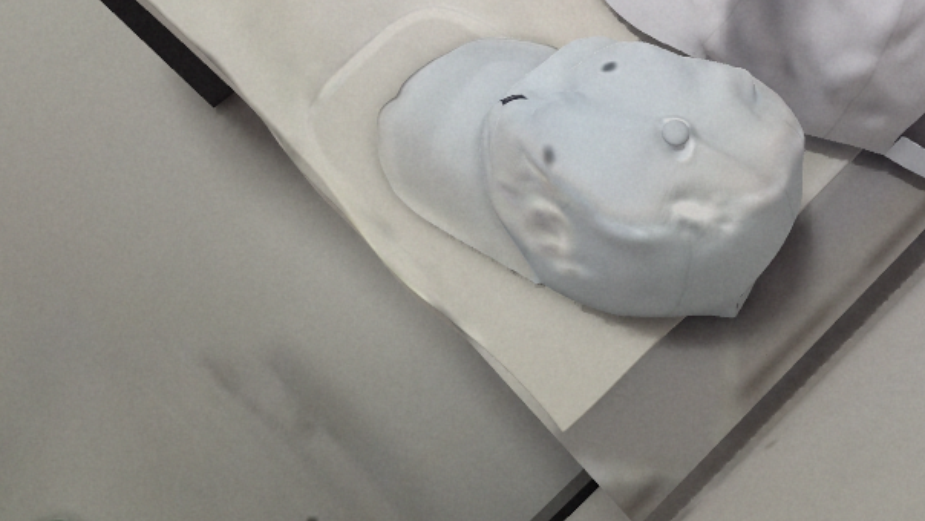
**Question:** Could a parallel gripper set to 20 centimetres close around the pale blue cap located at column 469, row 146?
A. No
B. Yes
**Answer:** B

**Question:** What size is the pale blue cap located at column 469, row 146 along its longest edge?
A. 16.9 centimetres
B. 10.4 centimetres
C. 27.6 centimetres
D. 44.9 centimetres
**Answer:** C

